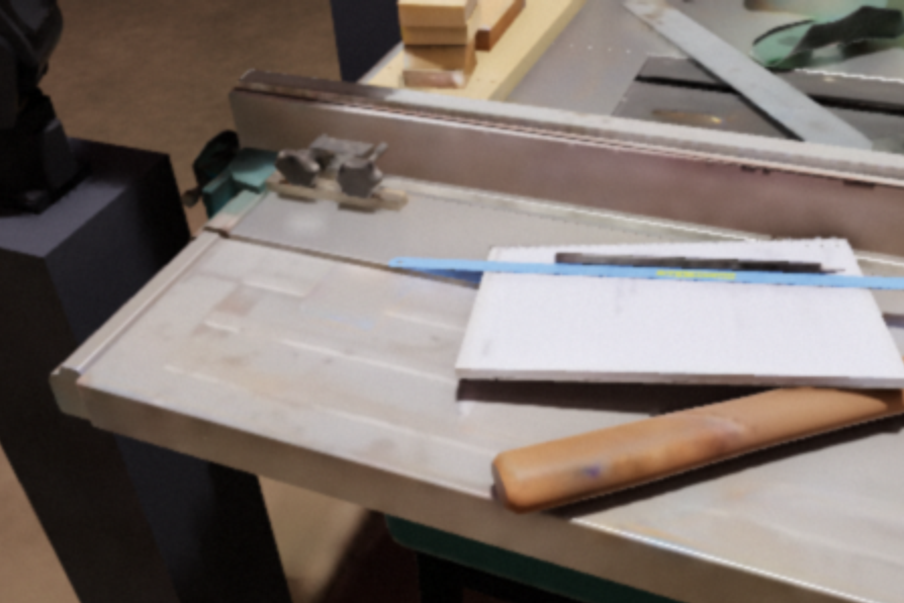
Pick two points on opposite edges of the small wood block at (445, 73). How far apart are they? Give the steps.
Real size ≈ 5.8 cm
Edges: (404, 86), (476, 65)
Size in the image = √((476 − 404)² + (86 − 65)²) = 75 px
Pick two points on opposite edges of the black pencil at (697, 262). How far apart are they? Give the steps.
Real size ≈ 15.6 cm
Edges: (554, 257), (845, 269)
Size in the image = √((845 − 554)² + (269 − 257)²) = 291 px
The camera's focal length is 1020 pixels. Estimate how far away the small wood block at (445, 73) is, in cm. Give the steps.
Depth = focal length × real size ÷ size in the image = 1020 × 5.8 ÷ 75 = 78.9 cm
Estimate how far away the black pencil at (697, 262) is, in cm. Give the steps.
Depth = focal length × real size ÷ size in the image = 1020 × 15.6 ÷ 291 = 54.7 cm
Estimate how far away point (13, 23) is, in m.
0.62
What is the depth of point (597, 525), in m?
0.46
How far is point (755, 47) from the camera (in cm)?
79.6
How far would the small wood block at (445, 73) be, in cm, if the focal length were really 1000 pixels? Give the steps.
Depth = focal length × real size ÷ size in the image = 1000 × 5.8 ÷ 75 = 77.3 cm
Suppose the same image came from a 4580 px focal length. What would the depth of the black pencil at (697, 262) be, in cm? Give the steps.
Depth = focal length × real size ÷ size in the image = 4580 × 15.6 ÷ 291 = 245.5 cm
